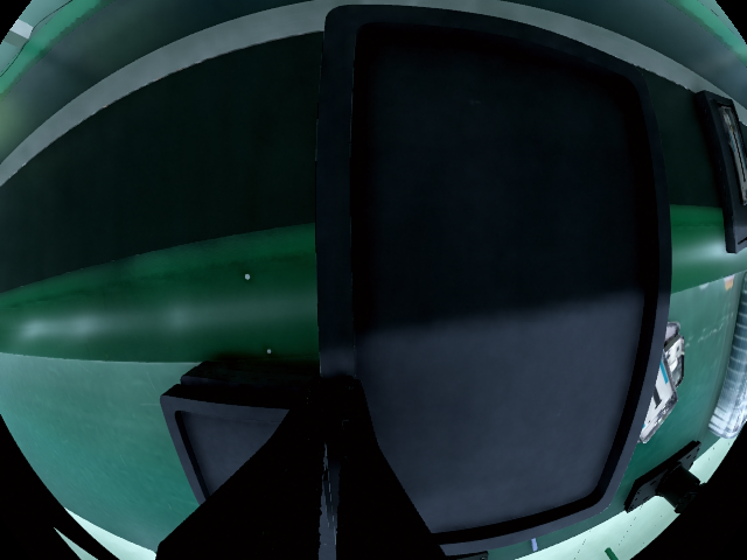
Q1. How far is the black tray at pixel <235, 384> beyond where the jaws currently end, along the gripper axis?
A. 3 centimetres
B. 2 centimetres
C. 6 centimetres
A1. C

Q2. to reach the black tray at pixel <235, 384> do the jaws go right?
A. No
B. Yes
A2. A

